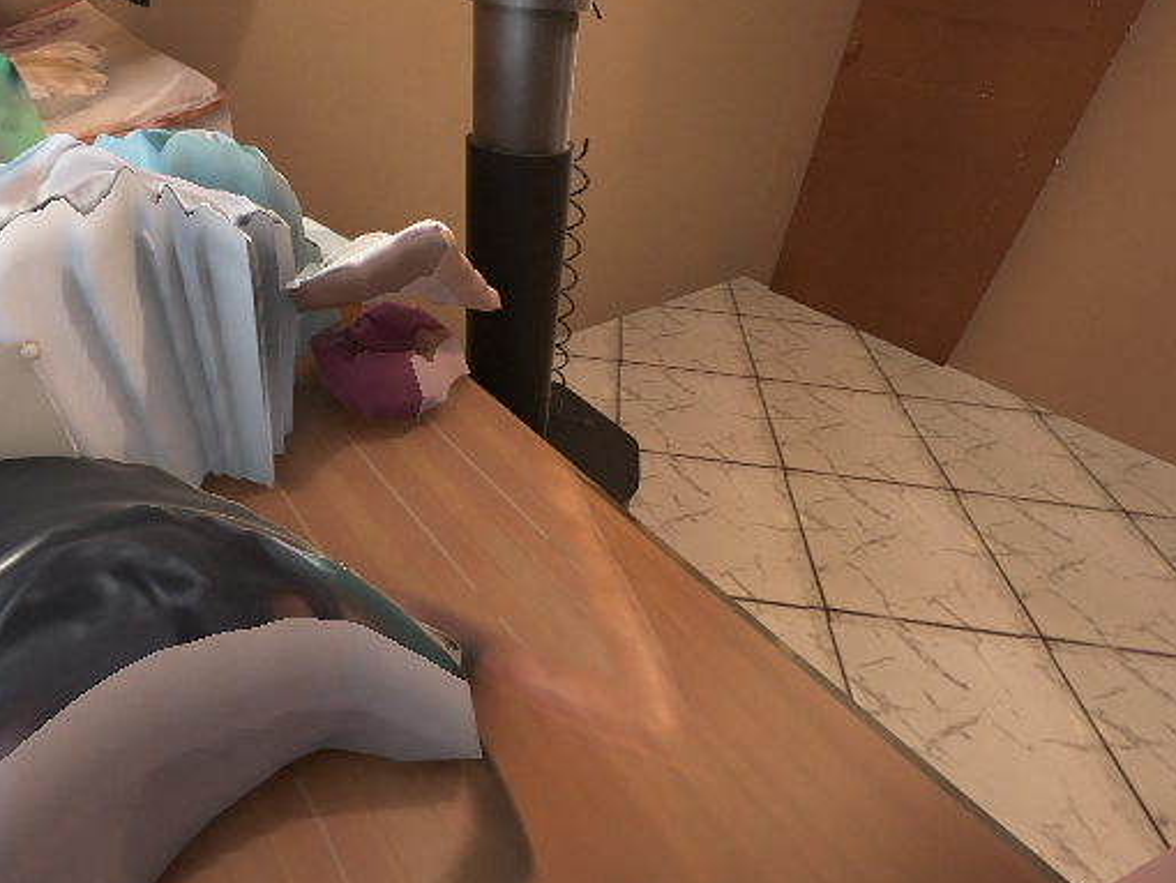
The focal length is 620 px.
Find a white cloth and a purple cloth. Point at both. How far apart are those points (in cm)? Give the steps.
White cloth: at (183, 349), depth ≈ 26.2 cm
Purple cloth: at (406, 360), depth ≈ 33.8 cm
Gap across the image ≈ 7.7 cm
Depth gap = 33.8 - 26.2 = 7.6 cm
Straight-line distance = sqrt(gap across the image^2 + depth gap^2) = sqrt(7.7^2 + 7.6^2) = 10.8 cm
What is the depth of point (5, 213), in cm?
20.9
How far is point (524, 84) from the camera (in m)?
0.78
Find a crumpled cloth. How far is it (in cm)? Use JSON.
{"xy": [344, 275], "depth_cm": 28.4}
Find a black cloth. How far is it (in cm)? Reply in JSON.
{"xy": [132, 632], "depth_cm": 15.2}
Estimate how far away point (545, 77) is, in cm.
78.3
